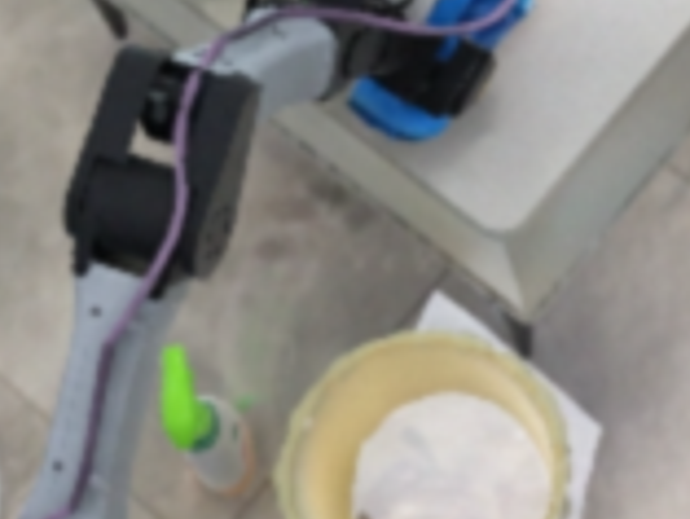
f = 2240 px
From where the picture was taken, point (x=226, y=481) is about 7.2ft away.
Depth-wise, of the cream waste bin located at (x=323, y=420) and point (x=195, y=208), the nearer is point (x=195, y=208).
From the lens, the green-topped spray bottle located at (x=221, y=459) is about 7.0ft away.
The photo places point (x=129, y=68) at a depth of 4.5ft.
